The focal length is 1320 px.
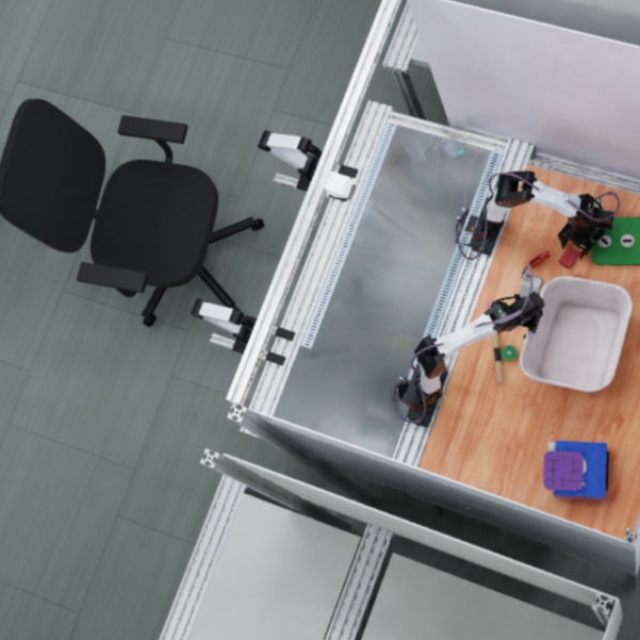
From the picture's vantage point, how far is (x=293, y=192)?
5.447m

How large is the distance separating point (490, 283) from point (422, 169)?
47.3 cm

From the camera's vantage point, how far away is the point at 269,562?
4295mm

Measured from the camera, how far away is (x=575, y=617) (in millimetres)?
4764

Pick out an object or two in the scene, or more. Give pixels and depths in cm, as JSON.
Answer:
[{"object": "white laundry basket", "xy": [590, 349], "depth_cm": 423.2}, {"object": "rod", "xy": [508, 350], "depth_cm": 427.3}, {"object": "tackle box", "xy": [599, 460], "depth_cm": 405.4}, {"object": "purple square slab", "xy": [564, 476], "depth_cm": 405.9}]

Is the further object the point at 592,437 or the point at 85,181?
the point at 85,181

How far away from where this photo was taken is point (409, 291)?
4416mm

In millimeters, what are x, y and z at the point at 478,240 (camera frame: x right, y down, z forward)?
(529, -266, 4399)

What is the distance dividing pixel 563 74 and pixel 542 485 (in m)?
1.278

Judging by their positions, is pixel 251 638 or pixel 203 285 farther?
pixel 203 285

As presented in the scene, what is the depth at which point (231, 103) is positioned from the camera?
5618 millimetres

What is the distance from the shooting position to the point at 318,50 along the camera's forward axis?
18.334ft

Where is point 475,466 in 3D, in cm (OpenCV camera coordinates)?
(49.7, 47.0, 422.2)

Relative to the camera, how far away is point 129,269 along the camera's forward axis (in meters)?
4.992

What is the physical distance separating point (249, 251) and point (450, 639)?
1.963 meters

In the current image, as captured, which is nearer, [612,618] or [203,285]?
[612,618]

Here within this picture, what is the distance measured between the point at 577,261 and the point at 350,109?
1169mm

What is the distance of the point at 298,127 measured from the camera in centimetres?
551.8
